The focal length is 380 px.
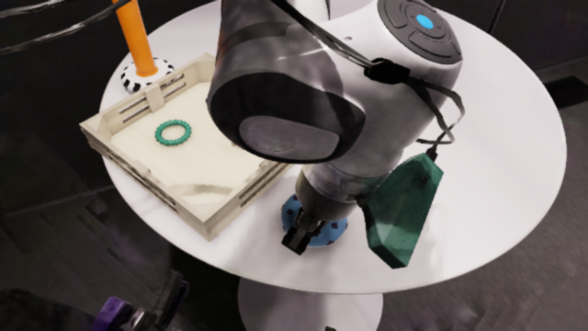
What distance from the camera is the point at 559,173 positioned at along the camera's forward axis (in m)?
0.646

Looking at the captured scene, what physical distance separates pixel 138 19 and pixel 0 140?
4.197ft

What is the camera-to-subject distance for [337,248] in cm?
54.5

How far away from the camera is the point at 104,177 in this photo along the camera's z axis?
74.84 inches

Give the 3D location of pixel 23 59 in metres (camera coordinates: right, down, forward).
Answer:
(-0.973, -0.382, 1.381)

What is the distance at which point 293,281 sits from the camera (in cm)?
51.1

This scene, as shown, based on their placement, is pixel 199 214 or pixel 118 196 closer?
pixel 199 214

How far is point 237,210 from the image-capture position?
565mm

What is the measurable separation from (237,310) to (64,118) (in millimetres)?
1069

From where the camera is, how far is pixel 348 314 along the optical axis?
153.0cm

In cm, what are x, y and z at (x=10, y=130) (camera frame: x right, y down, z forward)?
(-114.4, -14.3, 154.9)

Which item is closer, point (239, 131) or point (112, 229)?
point (239, 131)

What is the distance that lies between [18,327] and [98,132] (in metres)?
0.297

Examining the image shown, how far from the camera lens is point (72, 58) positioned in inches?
56.74

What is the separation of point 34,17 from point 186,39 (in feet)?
2.526

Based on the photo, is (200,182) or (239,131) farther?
(200,182)

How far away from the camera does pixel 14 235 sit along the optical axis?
177.5 cm
